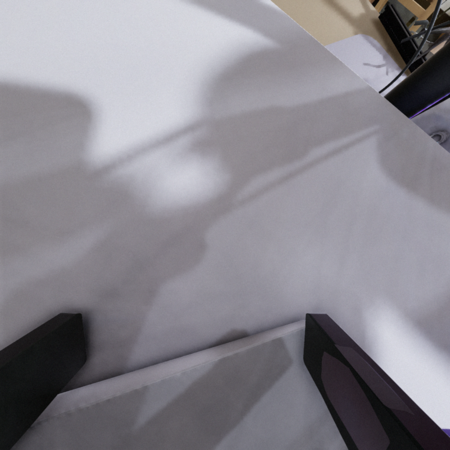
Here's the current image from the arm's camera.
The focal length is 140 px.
Question: How far must the arm move sideways so the gripper is aligned with the surface at [385, 336] in millimeters? Reply in plain English.
Answer: Probably 99mm right.

Question: Left or right: where is the surface at [135, 44] relative to the jaws? Reply in plain English.
Answer: Easy: left.

Question: What left/right and up/down correction puts the surface at [40, 82] dead ahead of the jaws in millimeters? Reply in plain English.
Answer: Roughly 84mm left and 117mm up.

Question: Forward gap along the tool axis between gripper tips and the surface at [135, 44] in millimeters? Reply in plain English.
Answer: Estimated 30mm.

Question: Based on the wrist camera, what up or down move of the end effector aligns it with the surface at [385, 336] in millimeters? Reply in plain English.
Answer: Around 18mm down, I think.

